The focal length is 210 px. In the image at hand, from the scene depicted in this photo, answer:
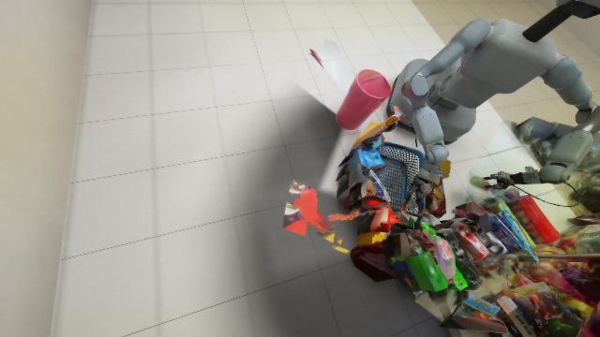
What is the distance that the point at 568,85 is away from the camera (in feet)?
3.171

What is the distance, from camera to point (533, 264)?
1213 mm

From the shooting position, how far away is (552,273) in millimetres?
1095

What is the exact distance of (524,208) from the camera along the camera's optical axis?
1.209m

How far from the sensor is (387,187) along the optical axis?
1407 millimetres

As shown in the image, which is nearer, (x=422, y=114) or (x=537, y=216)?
(x=422, y=114)

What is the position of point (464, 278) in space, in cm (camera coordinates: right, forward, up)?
(84.4, 106.7, -56.5)

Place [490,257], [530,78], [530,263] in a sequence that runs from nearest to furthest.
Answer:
[530,78] < [490,257] < [530,263]

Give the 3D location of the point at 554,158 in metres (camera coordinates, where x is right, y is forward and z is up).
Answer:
(1.290, 1.055, 0.050)

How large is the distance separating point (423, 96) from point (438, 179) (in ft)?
2.037

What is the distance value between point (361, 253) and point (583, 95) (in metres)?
1.296

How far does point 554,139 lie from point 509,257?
1.263 metres

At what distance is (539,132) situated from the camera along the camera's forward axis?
5.547 feet

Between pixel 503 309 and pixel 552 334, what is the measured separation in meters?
0.224

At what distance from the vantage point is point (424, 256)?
1003 mm

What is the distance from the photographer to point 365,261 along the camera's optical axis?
1107 mm

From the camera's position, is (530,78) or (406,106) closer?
(530,78)
